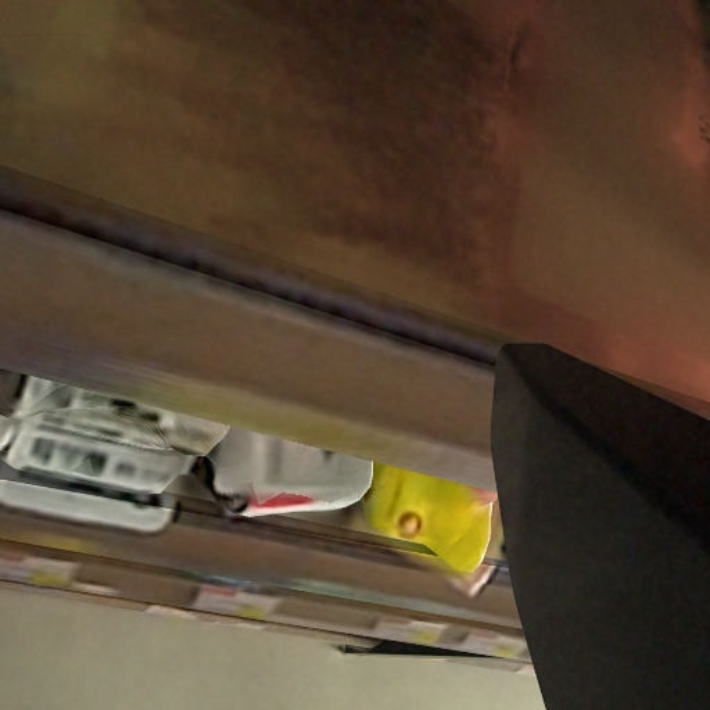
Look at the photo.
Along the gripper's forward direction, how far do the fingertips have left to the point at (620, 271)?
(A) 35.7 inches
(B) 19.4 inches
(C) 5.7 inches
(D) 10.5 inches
(C) 5.7 inches
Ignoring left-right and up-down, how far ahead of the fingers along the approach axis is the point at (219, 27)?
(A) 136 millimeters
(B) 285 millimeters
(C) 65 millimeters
(A) 136 millimeters
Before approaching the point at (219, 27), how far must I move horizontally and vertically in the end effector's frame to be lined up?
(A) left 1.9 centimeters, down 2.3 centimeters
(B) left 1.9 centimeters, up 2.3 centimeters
(B) left 1.9 centimeters, up 2.3 centimeters
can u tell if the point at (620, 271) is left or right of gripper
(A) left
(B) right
(B) right
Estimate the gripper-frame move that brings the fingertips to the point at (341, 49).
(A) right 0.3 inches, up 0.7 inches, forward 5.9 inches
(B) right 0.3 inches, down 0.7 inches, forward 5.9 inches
(A) right 0.3 inches, up 0.7 inches, forward 5.9 inches
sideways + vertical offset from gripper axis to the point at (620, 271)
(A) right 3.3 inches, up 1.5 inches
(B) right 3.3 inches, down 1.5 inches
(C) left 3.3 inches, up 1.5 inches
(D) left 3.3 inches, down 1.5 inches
(B) right 3.3 inches, down 1.5 inches
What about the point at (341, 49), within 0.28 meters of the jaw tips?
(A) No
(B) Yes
(B) Yes
